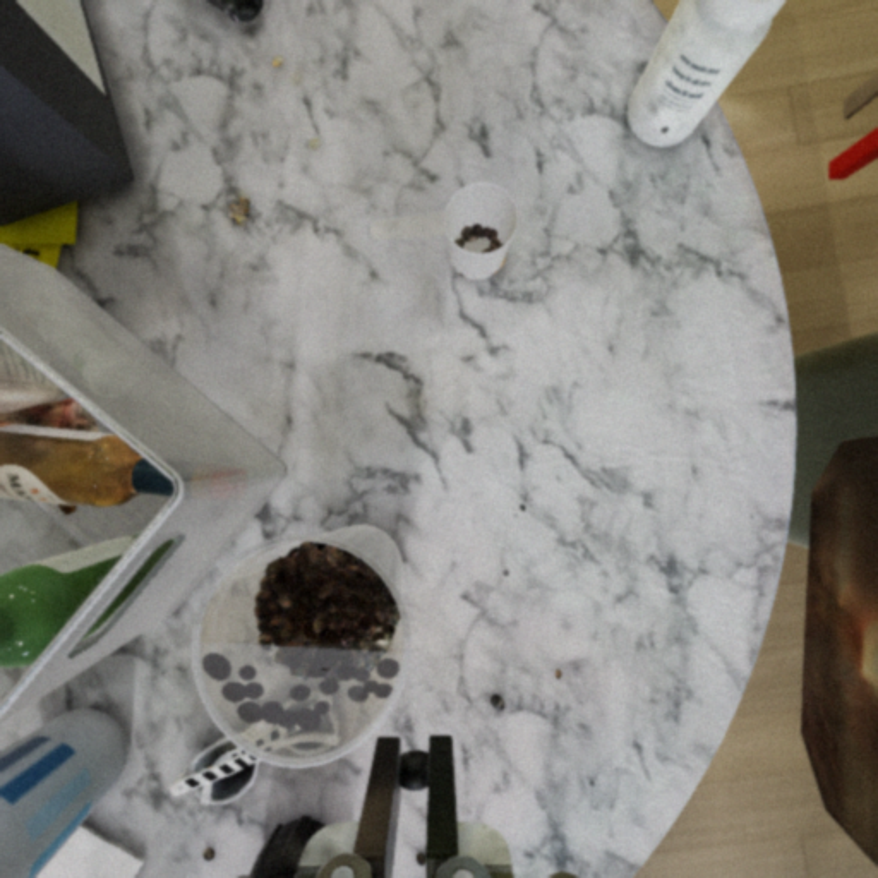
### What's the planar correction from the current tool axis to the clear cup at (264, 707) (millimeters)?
The in-plane displacement from the gripper axis to the clear cup at (264, 707) amounts to 70 mm to the left and 17 mm down.

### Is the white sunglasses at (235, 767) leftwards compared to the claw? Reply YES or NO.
YES

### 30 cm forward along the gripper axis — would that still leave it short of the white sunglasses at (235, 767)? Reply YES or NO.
NO

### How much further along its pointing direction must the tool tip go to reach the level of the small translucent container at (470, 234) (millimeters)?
Something like 174 mm.

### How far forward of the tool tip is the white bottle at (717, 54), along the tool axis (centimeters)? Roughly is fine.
10 cm or so.

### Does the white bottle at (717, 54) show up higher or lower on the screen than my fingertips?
In the camera image, the white bottle at (717, 54) appears higher than the fingertips.

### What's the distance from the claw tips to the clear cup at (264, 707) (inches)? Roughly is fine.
Around 4 in, I'd say.

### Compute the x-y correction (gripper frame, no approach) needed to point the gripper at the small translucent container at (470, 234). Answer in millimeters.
The in-plane displacement from the gripper axis to the small translucent container at (470, 234) amounts to 30 mm to the right and 253 mm up.

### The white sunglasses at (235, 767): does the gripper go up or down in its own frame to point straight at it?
In the gripper's own frame, the vertical direction toward the white sunglasses at (235, 767) is down.

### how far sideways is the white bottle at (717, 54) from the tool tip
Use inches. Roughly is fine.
6 in to the right to line up with the white bottle at (717, 54).

